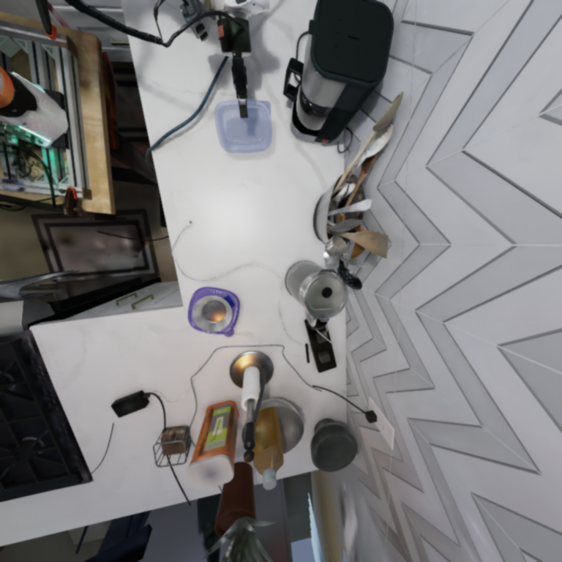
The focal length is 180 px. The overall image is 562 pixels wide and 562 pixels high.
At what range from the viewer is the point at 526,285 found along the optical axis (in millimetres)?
240

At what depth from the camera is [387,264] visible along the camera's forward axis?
49.6 centimetres

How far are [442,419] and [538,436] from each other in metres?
0.159

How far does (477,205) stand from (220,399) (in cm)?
97.6

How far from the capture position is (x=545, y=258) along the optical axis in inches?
8.76

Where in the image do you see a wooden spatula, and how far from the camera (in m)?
(380, 244), 0.408 m

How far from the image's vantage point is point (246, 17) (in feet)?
1.432

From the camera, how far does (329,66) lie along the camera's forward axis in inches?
14.93

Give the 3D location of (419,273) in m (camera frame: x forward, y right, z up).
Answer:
(0.399, 0.299, 0.017)

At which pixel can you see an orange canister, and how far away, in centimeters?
(201,476), 58.3 centimeters

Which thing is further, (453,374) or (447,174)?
(453,374)

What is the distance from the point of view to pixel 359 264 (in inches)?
19.99

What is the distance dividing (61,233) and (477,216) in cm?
222.4

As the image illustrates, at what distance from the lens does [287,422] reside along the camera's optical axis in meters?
0.829

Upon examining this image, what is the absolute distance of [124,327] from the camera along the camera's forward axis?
676 millimetres

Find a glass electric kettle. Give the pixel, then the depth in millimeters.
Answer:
[326,299], 500 millimeters

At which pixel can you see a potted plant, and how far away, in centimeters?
(238, 517), 72.2 centimeters

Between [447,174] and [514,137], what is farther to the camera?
[447,174]

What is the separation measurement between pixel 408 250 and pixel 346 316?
0.417 metres

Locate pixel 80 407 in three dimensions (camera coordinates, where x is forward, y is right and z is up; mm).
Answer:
(714, -777, -491)

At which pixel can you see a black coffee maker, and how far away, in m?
(339, 82), 0.395 m

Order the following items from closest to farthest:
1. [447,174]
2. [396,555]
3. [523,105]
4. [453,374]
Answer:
[523,105], [447,174], [453,374], [396,555]

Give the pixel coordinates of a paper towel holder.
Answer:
(245,373)
